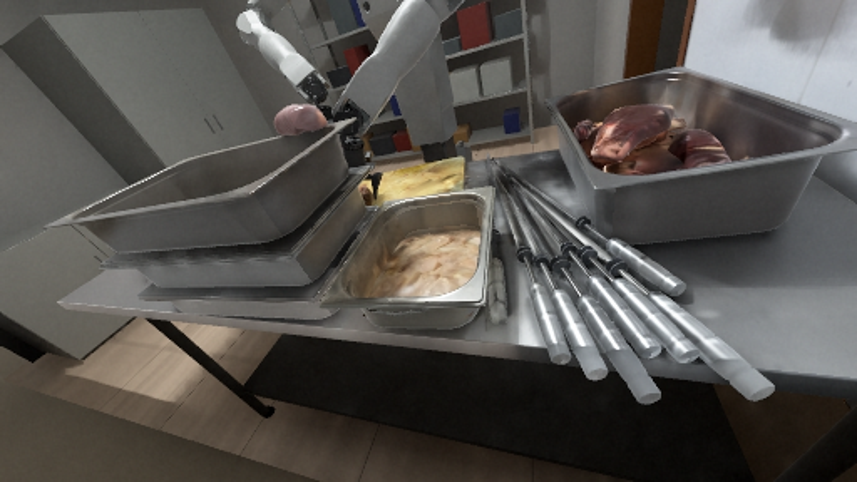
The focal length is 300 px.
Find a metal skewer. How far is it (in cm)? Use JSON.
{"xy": [710, 350], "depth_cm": 33.5}
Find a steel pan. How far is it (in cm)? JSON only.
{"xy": [174, 196], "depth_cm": 73.9}
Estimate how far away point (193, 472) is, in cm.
126.9
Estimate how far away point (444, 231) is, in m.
0.691
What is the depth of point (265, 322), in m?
0.624
